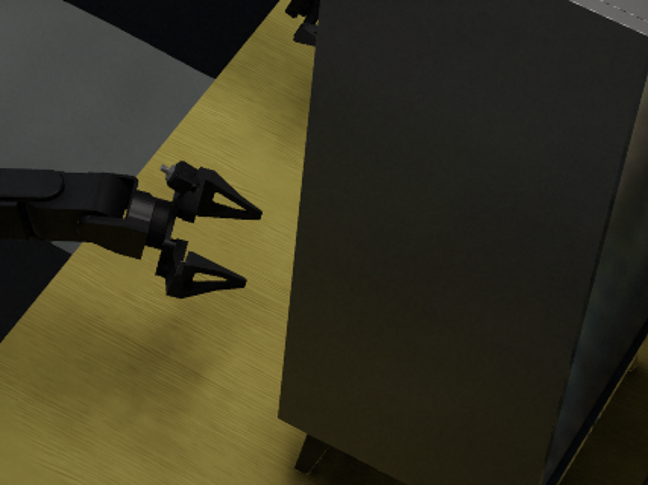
- the spot at pixel (519, 188) distance from lens: 8 feet
- the spot at pixel (613, 265) distance from lens: 8 feet
- the spot at pixel (316, 362) distance from lens: 9 feet
- the spot at pixel (612, 90) distance from lens: 7 feet
- the spot at pixel (100, 332) distance from lens: 10 feet
- the spot at pixel (205, 56) distance from lens: 14 feet
- the spot at pixel (208, 205) distance to camera: 9 feet
- measured distance the spot at pixel (612, 90) to the spot at pixel (100, 332): 3 feet
